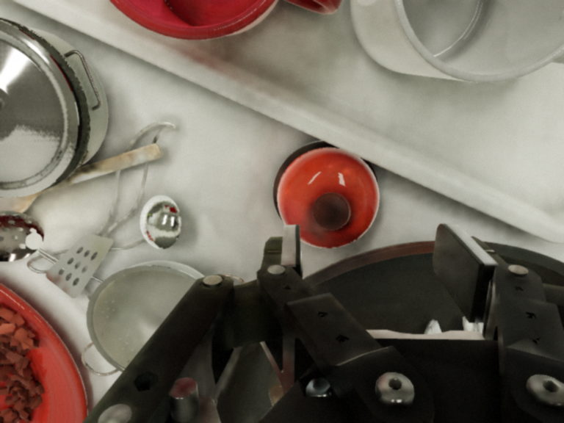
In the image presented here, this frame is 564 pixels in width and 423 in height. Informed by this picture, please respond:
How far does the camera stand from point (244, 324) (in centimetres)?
11.6

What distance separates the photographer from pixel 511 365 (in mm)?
74

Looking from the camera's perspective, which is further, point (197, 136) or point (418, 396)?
point (197, 136)

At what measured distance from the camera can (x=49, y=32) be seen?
243mm

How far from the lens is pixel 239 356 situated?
0.302 m

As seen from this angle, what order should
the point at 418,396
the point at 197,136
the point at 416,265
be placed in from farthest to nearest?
1. the point at 416,265
2. the point at 197,136
3. the point at 418,396

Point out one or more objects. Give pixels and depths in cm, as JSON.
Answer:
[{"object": "wire handled utensil", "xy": [98, 241], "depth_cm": 28.1}, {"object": "steel slotted spoon", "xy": [21, 254], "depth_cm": 29.4}, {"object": "small steel ladle", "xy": [153, 221], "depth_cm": 26.4}]

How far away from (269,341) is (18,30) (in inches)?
8.08

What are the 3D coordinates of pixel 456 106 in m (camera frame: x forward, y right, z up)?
(0.253, 0.110, 0.066)

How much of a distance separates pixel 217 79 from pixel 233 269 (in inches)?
5.51

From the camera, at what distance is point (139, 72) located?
251 mm

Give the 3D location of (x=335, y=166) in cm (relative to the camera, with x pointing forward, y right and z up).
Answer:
(24.1, 3.2, 2.7)

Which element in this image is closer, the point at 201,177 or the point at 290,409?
the point at 290,409

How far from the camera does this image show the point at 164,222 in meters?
0.263

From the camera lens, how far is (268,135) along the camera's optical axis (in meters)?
0.265

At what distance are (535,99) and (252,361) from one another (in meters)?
0.272

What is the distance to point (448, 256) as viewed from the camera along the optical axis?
15.0 centimetres

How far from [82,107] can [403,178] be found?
204mm
